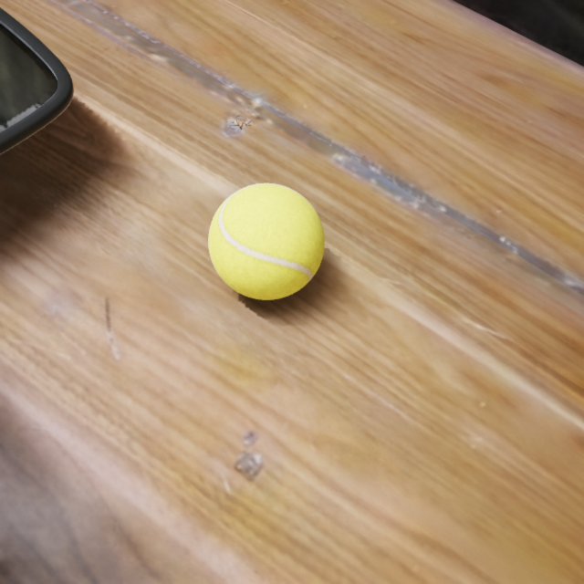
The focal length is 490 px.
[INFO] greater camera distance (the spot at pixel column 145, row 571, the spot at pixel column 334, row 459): the spot at pixel column 334, row 459
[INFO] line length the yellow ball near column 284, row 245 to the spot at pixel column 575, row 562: 8.5 inches
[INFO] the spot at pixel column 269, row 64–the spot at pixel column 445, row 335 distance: 10.3 inches
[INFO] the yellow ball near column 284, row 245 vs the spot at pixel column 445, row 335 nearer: the yellow ball near column 284, row 245
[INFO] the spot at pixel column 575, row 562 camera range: 9.7 inches
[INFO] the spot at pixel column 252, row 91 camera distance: 15.0 inches
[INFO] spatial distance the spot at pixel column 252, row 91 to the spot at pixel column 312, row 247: 7.4 inches
